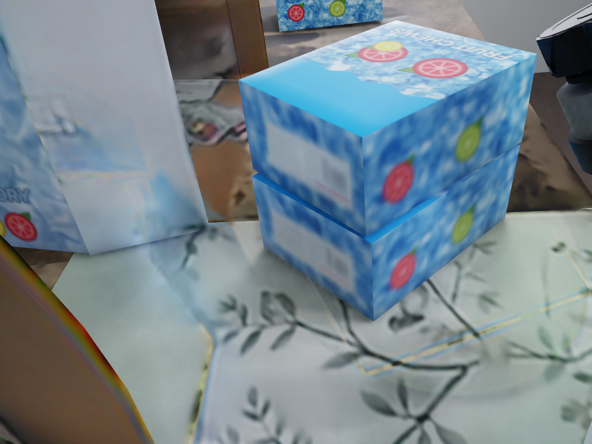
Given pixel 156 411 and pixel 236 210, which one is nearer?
pixel 156 411

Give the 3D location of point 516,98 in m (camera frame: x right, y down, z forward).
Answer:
(0.192, -0.108, 0.482)

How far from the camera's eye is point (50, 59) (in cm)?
47.0

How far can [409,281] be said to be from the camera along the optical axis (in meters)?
0.486

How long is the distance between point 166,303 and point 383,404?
0.224 m

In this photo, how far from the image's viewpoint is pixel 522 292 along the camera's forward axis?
0.483 metres

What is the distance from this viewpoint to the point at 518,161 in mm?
667

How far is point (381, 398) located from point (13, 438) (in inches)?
10.59

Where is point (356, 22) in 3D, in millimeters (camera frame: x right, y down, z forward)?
(125, -412, 1142)

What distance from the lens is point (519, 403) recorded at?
0.396 meters

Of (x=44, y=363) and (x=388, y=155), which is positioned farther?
(x=388, y=155)

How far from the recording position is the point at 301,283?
0.521 m

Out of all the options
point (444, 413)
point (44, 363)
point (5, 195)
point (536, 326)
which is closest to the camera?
point (44, 363)

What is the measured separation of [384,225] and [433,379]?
0.123 m

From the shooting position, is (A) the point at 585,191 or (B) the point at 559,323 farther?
(A) the point at 585,191

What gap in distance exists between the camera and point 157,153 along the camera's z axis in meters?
0.539

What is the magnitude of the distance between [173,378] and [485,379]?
243mm

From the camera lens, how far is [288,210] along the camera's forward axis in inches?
19.59

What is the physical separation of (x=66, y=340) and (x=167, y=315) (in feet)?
1.197

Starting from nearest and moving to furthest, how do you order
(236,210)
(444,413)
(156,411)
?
(444,413), (156,411), (236,210)

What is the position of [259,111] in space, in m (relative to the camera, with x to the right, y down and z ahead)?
(-0.032, -0.095, 0.478)

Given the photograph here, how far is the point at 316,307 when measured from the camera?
0.494 metres

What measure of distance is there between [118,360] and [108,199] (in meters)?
0.170
